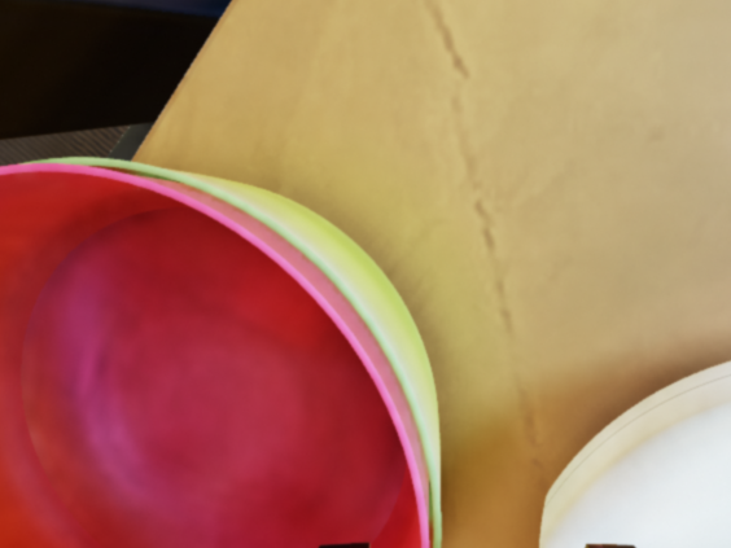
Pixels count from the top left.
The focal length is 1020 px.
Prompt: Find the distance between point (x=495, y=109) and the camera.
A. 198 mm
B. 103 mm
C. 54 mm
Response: A.

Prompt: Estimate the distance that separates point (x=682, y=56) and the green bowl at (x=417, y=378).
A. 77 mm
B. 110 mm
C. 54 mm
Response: A.

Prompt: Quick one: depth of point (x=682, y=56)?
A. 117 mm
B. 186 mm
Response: B.

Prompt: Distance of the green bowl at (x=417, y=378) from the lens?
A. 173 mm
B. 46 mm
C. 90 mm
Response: A.

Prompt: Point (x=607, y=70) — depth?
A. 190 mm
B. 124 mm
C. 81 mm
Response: A.

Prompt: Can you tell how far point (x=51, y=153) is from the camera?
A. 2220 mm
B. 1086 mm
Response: B.

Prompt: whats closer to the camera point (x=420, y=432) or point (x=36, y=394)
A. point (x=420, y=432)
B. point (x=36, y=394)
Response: A.

